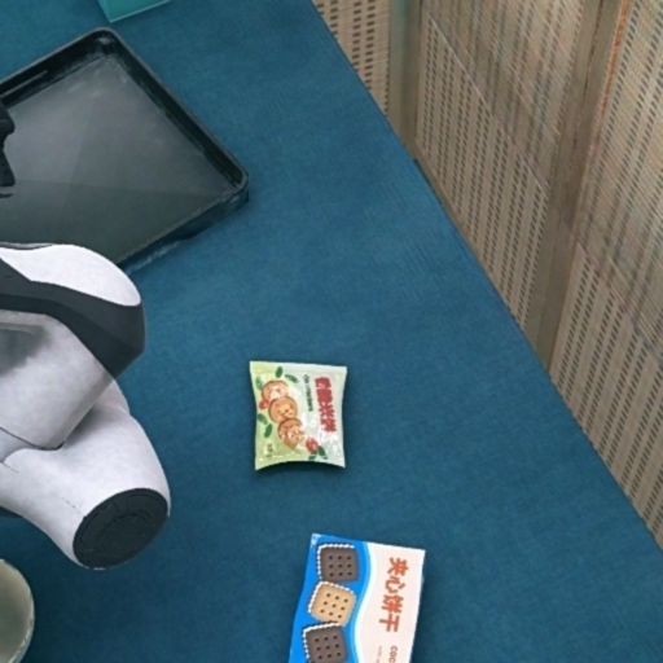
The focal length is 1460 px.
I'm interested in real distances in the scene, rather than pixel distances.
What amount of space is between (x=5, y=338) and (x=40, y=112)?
28.00 inches

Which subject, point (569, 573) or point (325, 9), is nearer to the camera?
point (569, 573)

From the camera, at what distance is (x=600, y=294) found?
1874mm

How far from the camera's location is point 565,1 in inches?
65.86

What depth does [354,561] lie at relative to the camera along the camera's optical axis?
122.7 centimetres

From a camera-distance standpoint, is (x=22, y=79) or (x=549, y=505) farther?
(x=22, y=79)

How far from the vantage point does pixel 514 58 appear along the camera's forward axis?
73.66 inches

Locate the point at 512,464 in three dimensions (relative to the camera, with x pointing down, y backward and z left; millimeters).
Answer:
(121, -1333, -165)

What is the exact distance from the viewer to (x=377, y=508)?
1.310 metres

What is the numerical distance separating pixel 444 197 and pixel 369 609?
1.239m

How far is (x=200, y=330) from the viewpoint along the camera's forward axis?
1.415 m

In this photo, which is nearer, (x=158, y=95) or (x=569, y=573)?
(x=569, y=573)

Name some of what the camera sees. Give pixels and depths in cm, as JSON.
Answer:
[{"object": "snack bag", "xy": [292, 435], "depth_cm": 131.9}]

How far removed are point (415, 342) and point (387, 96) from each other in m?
1.035

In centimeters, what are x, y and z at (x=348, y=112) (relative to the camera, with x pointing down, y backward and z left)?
(-23.6, -156.6, -1.9)

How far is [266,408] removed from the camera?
1334 mm

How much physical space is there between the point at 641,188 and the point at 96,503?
918 mm

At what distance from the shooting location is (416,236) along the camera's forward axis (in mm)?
1475
